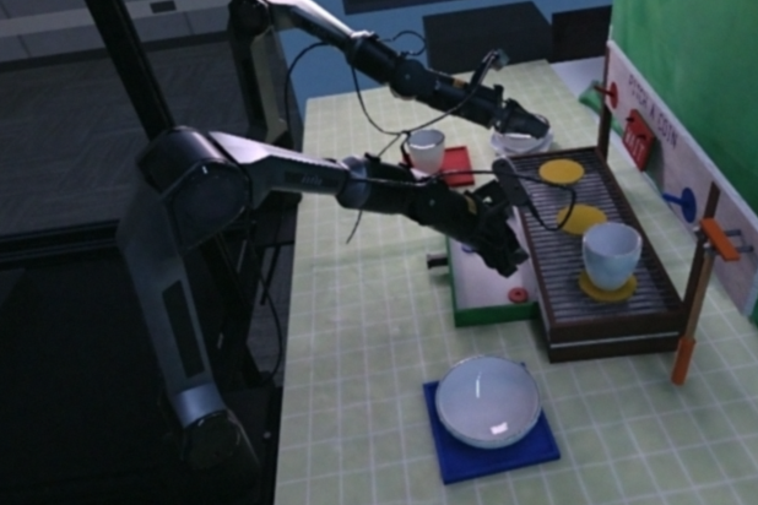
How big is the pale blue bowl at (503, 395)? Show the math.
Real size ~ 12.6 cm
Edge pixels: (435, 402), (540, 402)
Size in pixels = 540 - 435 = 105 px
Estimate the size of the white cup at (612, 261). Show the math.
Real size ~ 9.1 cm
Edge pixels: (612, 221), (612, 290)
Size in pixels = 290 - 221 = 69 px
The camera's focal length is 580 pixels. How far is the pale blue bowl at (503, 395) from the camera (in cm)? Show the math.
Distance from the camera = focal length * real size / size in pixels = 580 * 12.6 / 105 = 69.6 cm
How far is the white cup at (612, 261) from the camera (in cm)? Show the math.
Distance from the camera = focal length * real size / size in pixels = 580 * 9.1 / 69 = 76.5 cm
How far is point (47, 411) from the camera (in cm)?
87.4
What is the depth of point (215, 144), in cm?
54.1
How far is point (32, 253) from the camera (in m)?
1.16
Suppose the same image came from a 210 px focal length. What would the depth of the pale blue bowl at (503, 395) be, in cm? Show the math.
Distance from the camera = focal length * real size / size in pixels = 210 * 12.6 / 105 = 25.2 cm
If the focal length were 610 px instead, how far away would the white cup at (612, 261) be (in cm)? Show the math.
Distance from the camera = focal length * real size / size in pixels = 610 * 9.1 / 69 = 80.4 cm
